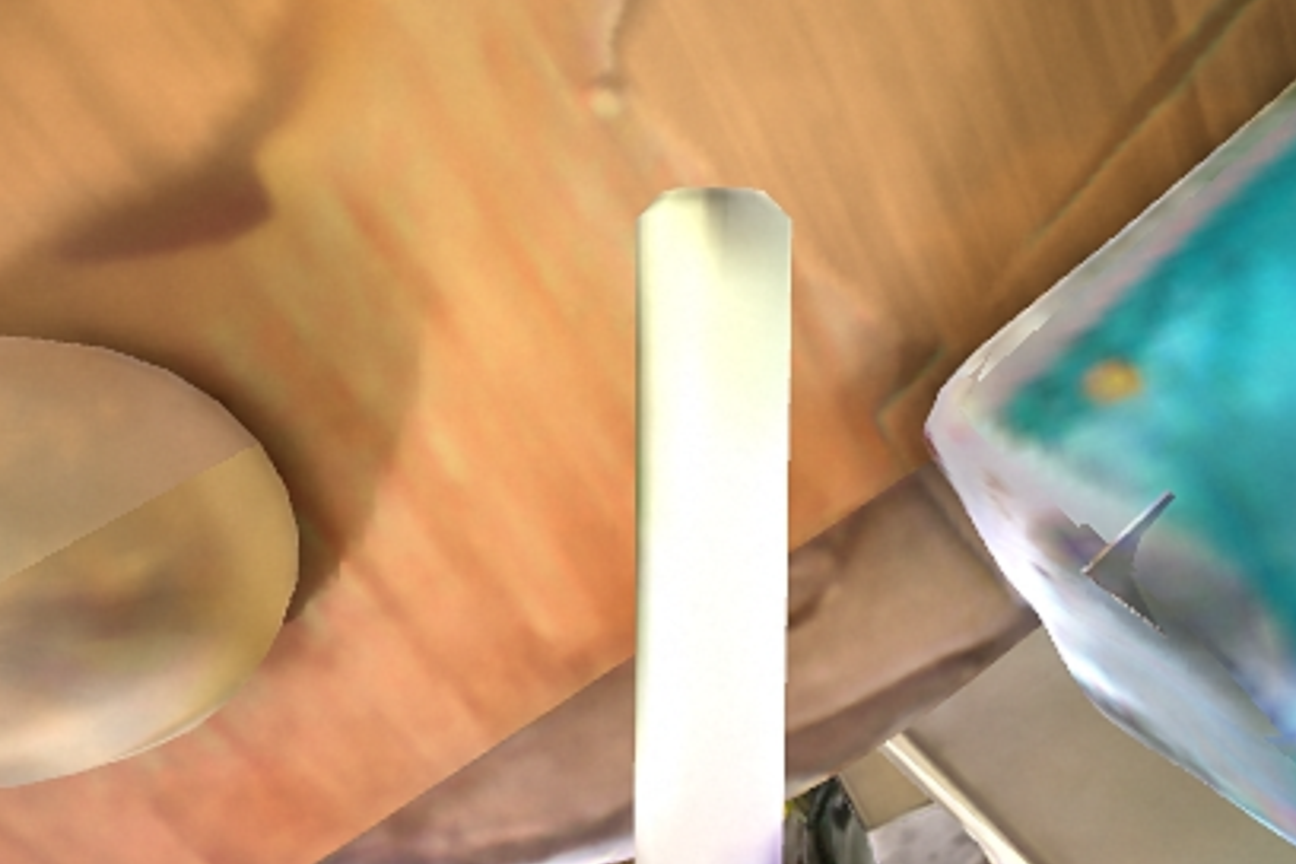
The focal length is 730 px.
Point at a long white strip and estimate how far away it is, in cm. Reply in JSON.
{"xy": [687, 640], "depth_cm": 6.7}
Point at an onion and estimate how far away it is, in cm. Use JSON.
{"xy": [106, 614], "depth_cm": 9.3}
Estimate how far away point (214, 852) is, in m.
0.14
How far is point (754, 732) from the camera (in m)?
0.07
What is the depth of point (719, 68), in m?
0.12
